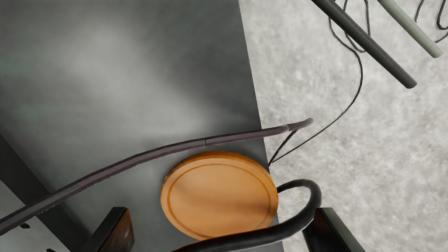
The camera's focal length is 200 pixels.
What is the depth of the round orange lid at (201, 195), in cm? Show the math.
Physical span ~ 6.6 cm
Endpoints: (161, 204), (273, 181)
Apparent span = sqrt((273 - 161)**2 + (204 - 181)**2) = 114 px
Distance from the camera = focal length * physical span / apparent span = 200 * 6.6 / 114 = 11.6 cm
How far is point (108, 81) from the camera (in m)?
0.091
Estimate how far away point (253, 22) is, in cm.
83.1
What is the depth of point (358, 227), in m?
1.401
